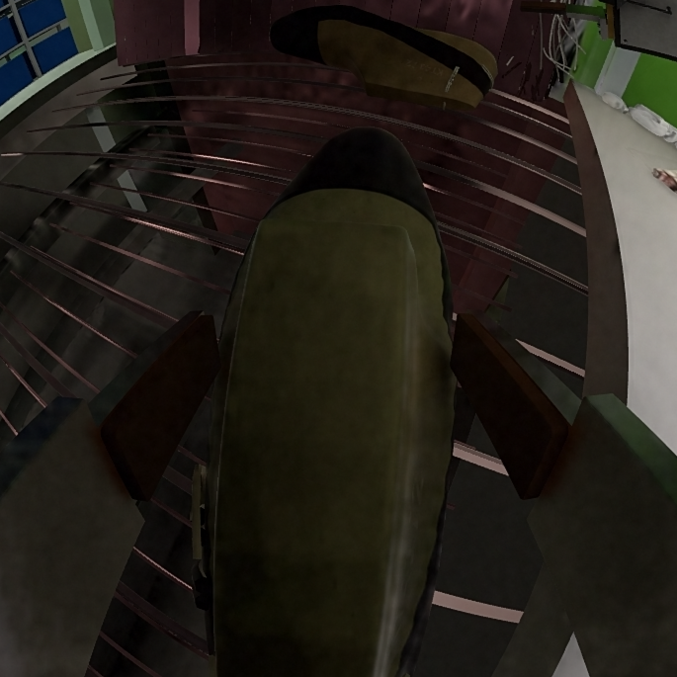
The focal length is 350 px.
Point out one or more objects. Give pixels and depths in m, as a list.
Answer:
- white rag (659, 126): 0.211 m

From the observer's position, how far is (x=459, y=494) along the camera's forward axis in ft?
1.008

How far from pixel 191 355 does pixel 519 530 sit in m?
0.200

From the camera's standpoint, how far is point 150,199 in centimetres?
94.5

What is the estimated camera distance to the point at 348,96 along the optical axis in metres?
0.579

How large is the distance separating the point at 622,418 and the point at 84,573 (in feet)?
0.236

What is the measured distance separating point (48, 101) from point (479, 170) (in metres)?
0.865

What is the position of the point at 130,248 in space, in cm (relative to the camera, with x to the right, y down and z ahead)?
(-33.8, -14.9, 48.2)

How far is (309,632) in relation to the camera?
0.087 feet

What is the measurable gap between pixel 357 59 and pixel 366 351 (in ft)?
1.228

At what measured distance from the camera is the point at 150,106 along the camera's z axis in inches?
23.79

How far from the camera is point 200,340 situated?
7.3cm

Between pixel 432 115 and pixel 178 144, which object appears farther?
pixel 178 144

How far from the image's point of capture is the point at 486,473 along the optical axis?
263mm

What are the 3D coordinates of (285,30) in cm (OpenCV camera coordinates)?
(-6.2, -35.5, 28.3)

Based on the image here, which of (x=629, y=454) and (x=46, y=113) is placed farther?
(x=46, y=113)

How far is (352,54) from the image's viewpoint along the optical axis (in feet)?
0.913

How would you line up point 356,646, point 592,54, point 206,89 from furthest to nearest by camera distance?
point 206,89 → point 592,54 → point 356,646
